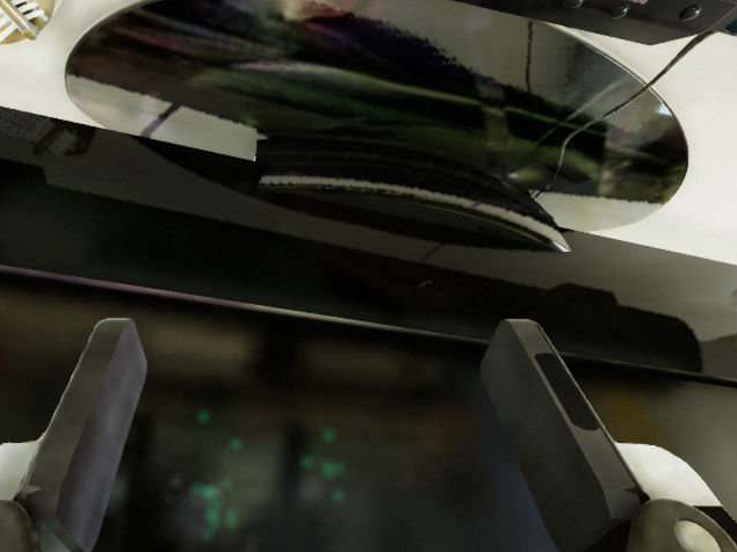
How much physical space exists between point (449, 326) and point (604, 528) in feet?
0.451

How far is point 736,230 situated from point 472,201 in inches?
10.94

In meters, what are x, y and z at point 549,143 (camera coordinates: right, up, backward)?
(0.103, 0.082, -0.263)

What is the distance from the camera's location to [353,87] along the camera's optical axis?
20.9 centimetres

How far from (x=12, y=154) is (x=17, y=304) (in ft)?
0.236

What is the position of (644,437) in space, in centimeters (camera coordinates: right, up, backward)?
(13.0, -7.6, -25.0)

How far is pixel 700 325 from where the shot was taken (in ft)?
0.970

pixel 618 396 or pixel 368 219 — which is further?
pixel 618 396

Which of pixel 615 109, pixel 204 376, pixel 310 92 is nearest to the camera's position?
pixel 204 376

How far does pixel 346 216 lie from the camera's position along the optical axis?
22.0 cm

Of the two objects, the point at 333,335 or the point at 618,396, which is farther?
the point at 618,396

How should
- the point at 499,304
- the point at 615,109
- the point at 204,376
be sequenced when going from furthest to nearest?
1. the point at 499,304
2. the point at 615,109
3. the point at 204,376

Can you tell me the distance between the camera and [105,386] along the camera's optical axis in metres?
0.076

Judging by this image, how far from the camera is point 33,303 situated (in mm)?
145

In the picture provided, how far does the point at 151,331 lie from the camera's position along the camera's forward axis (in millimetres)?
162

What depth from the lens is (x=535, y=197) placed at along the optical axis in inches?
12.16

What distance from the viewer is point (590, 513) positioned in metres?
0.083

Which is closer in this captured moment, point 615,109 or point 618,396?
point 615,109

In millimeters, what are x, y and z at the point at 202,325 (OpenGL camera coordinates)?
(-74, -21, -172)

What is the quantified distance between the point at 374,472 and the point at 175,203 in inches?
5.73

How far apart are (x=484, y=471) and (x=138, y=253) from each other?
0.177 m

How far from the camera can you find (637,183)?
1.014 feet

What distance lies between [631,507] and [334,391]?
0.123m
